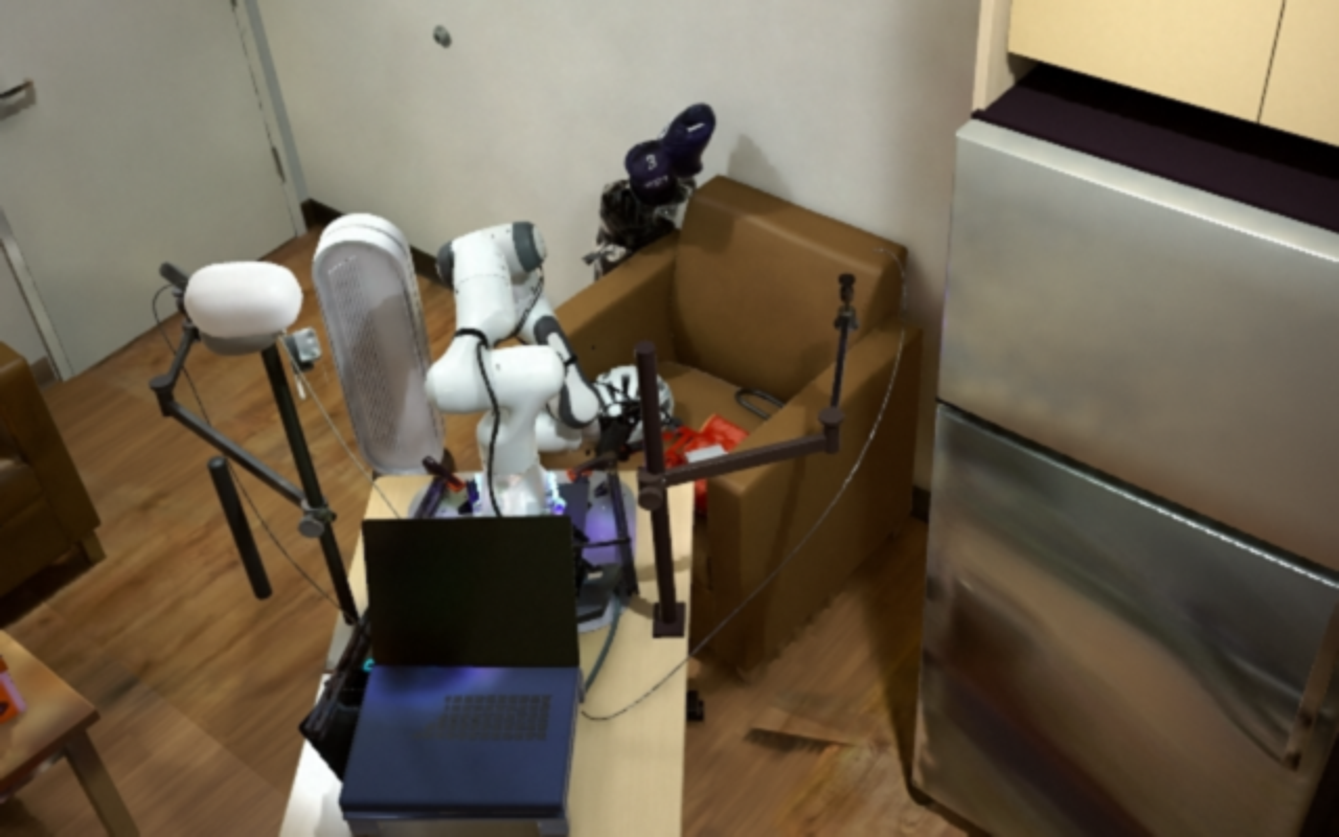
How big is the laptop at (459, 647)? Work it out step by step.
Real span: about 49.1 cm
Edges: (459, 517), (459, 813)
Span in pixels = 813 - 517 = 296 px
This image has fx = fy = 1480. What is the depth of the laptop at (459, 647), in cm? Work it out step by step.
Depth = focal length * real span / span in pixels = 1480 * 49.1 / 296 = 245.5 cm
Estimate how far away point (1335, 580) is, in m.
2.182
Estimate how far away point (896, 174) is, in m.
3.340
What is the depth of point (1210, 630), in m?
2.388
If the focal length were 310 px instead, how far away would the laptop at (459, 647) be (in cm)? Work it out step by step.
Depth = focal length * real span / span in pixels = 310 * 49.1 / 296 = 51.4 cm
